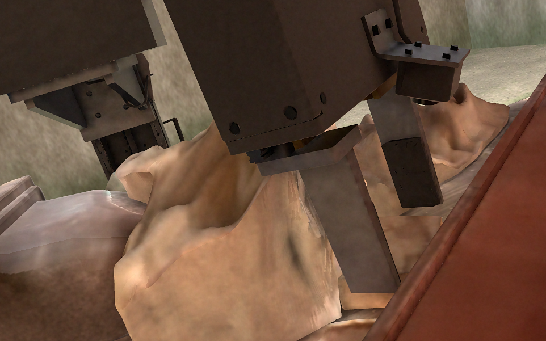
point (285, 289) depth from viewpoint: 8.9 inches
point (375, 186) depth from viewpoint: 12.6 inches
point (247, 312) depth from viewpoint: 8.6 inches
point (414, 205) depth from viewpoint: 11.2 inches
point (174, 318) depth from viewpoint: 8.7 inches
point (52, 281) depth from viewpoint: 9.6 inches
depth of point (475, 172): 14.0 inches
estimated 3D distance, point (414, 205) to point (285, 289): 4.2 inches
